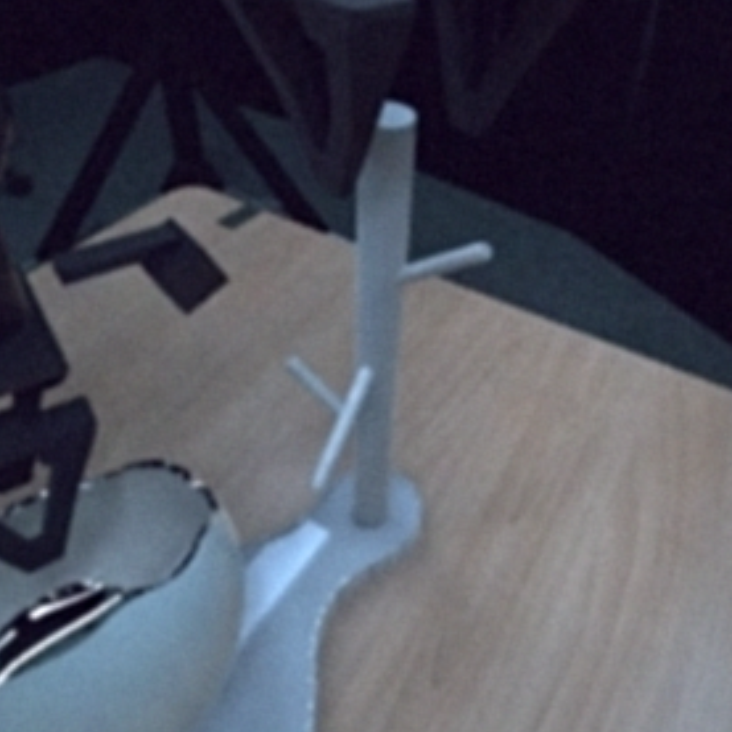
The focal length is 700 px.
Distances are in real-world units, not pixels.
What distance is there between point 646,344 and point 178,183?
1.138 meters

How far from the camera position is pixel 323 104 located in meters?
1.977

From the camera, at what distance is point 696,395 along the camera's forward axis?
0.482m

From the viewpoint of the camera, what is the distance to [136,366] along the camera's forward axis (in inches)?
20.22

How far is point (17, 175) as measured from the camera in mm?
1781

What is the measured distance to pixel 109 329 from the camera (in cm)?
54.0

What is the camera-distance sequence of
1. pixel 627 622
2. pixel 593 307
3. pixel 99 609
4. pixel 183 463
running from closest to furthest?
pixel 99 609 < pixel 627 622 < pixel 183 463 < pixel 593 307

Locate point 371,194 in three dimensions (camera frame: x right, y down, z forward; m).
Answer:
(0.002, -0.062, 0.248)

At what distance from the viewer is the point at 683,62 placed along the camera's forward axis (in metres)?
1.220

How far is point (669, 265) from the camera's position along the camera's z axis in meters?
1.456

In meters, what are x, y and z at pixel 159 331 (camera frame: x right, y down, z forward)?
(-0.146, -0.029, 0.537)

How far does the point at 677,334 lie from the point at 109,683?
1.391 metres

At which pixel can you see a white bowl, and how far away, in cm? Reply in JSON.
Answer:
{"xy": [70, 669], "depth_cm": 26.0}

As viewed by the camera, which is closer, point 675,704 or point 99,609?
point 99,609

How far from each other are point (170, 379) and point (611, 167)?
1281 mm

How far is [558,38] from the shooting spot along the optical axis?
1397 mm

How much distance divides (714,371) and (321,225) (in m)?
0.898

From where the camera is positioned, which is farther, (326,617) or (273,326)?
(273,326)
